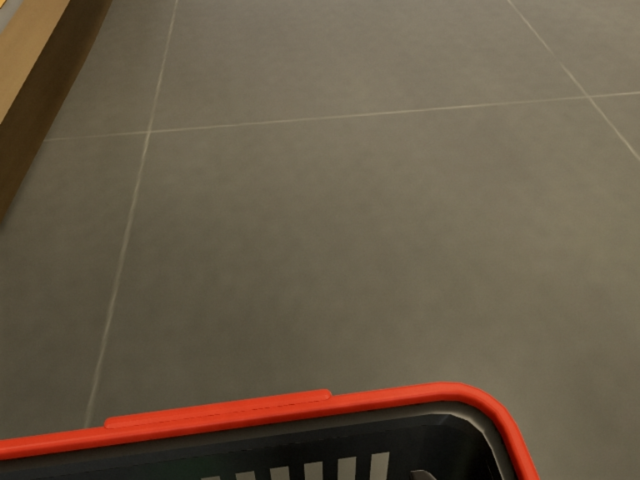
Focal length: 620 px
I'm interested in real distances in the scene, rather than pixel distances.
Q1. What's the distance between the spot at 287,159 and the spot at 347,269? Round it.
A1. 20 cm

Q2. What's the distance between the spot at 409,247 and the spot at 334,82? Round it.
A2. 36 cm

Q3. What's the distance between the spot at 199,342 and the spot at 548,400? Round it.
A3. 30 cm

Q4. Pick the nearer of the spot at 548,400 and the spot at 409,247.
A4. the spot at 548,400

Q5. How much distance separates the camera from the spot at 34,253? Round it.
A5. 65 cm

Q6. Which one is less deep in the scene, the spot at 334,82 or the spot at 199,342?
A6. the spot at 199,342

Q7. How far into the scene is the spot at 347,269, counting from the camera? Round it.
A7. 61 cm

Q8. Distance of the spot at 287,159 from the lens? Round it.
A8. 76 cm

